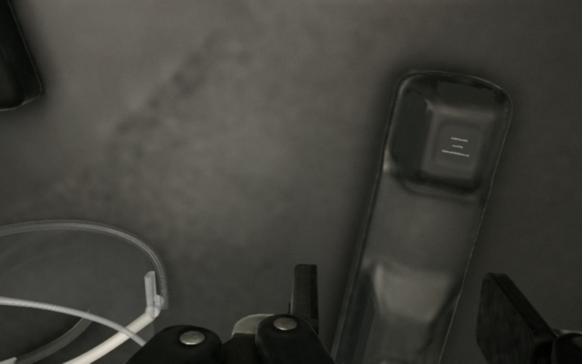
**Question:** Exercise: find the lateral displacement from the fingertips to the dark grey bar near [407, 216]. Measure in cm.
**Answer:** Right by 1.5 centimetres.

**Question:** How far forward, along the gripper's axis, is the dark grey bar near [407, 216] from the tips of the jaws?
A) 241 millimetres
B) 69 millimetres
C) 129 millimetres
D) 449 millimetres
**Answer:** B) 69 millimetres

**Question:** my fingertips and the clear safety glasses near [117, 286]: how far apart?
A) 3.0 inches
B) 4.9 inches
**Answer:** B) 4.9 inches

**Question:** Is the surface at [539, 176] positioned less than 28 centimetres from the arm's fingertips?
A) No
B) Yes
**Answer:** B) Yes

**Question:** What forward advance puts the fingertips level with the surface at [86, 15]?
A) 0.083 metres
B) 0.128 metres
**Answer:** A) 0.083 metres

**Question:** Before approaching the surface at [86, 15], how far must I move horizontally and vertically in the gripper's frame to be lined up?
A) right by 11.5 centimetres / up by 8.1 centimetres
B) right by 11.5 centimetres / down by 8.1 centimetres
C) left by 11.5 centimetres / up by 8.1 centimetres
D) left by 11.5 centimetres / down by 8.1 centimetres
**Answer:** C) left by 11.5 centimetres / up by 8.1 centimetres

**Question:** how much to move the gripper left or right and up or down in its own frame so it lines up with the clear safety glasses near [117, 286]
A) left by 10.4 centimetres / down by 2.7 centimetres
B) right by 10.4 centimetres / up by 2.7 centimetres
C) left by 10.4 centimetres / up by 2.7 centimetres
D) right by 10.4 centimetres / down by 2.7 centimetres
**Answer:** A) left by 10.4 centimetres / down by 2.7 centimetres

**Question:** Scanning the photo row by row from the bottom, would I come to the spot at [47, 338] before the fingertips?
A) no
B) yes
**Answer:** B) yes

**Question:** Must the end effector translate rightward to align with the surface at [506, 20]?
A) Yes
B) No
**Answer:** A) Yes

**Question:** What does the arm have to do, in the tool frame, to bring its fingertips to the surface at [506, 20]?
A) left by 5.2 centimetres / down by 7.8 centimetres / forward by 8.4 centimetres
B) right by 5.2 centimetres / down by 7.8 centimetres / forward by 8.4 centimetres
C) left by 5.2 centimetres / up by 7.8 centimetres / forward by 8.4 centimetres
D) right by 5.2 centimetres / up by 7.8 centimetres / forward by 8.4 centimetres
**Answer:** D) right by 5.2 centimetres / up by 7.8 centimetres / forward by 8.4 centimetres

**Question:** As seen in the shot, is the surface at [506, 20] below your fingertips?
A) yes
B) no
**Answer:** B) no

